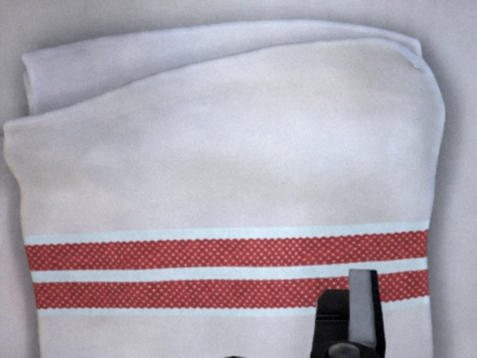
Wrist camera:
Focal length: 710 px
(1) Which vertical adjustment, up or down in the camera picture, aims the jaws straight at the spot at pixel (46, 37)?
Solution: For the jaws to point directly at the spot at pixel (46, 37), the camera frame direction is up.
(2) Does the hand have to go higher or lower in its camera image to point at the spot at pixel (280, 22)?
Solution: In the camera picture, the vertical way to aim at the spot at pixel (280, 22) is up.
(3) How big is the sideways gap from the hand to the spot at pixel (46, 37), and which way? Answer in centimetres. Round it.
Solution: The side offset from the fingertips to the spot at pixel (46, 37) works out to 14 cm to the left.
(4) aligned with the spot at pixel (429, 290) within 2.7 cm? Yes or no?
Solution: No
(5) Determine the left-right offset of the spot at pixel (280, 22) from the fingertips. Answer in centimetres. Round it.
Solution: Compared with the fingertips, the spot at pixel (280, 22) sits off to the side by 5 cm to the left.
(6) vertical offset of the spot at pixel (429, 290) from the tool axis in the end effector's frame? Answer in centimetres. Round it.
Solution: The TCP, moving up or down in the gripper frame to center on the spot at pixel (429, 290), needs to go 4 cm down.
